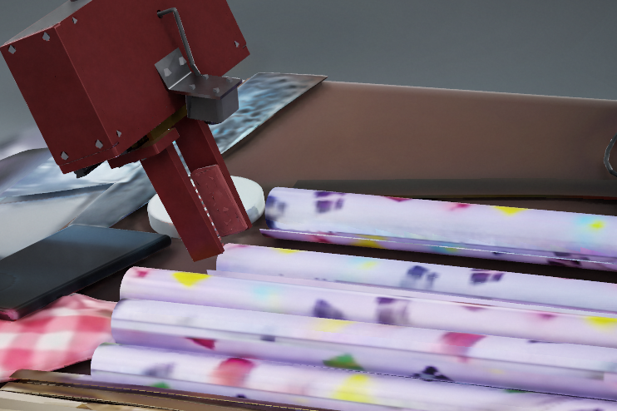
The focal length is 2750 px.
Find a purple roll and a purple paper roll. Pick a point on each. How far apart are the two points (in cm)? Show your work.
Purple roll: at (533, 373), depth ~ 147.9 cm
Purple paper roll: at (565, 243), depth ~ 168.3 cm
Gap across the image ~ 7.9 cm
Depth gap = 168.3 - 147.9 = 20.4 cm
Distance = sqrt(gap across the image**2 + depth gap**2) = sqrt(7.9**2 + 20.4**2) = 21.9 cm
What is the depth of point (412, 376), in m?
1.524
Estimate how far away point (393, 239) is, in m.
1.749
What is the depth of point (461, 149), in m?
1.888
